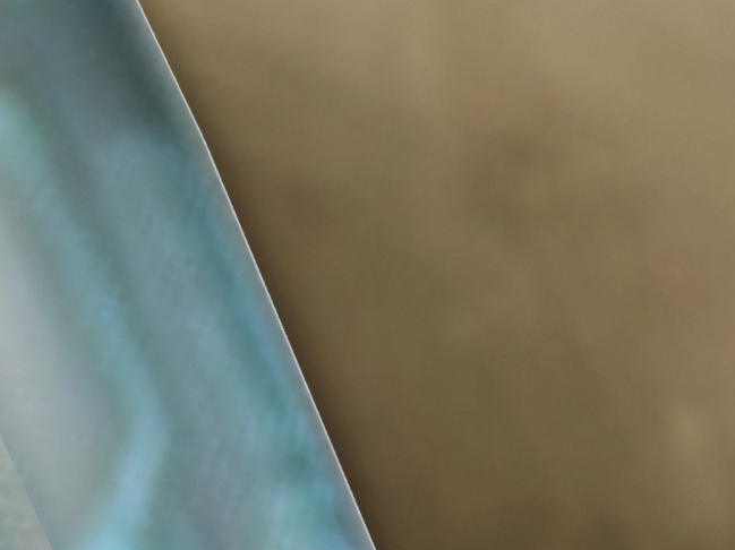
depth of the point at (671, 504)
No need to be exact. Around 0.18m.
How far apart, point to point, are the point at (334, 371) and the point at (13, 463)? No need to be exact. It's about 0.05m.
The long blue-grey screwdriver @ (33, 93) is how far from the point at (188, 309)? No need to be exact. Somewhere around 0.02m.
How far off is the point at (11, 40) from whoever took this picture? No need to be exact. It's about 0.13m away.
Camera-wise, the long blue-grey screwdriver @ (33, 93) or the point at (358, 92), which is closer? The long blue-grey screwdriver @ (33, 93) sits closer.
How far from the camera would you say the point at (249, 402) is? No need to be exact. I'd say 0.13m.
